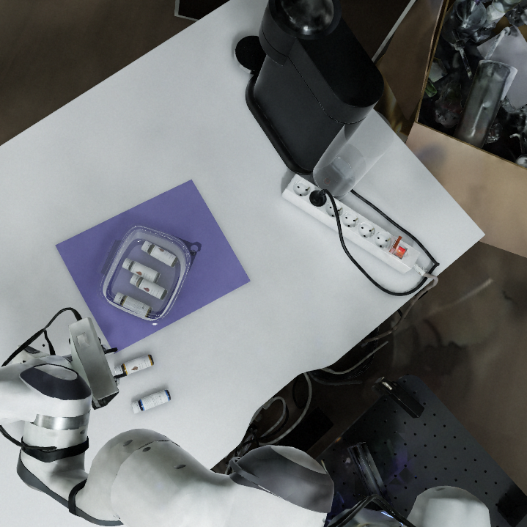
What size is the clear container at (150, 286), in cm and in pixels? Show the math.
Physical size ~ 18.8 cm
Edge pixels: (124, 314), (162, 230)
Size in pixels = sqrt((162 - 124)**2 + (314 - 230)**2) = 92 px
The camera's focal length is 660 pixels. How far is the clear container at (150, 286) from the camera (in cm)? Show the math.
Distance = focal length * physical size / size in pixels = 660 * 18.8 / 92 = 134.9 cm
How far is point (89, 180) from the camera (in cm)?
142.4
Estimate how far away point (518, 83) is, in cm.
195.5
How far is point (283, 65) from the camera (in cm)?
131.3
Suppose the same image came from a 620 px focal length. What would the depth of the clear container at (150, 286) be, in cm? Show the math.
Distance = focal length * physical size / size in pixels = 620 * 18.8 / 92 = 126.7 cm
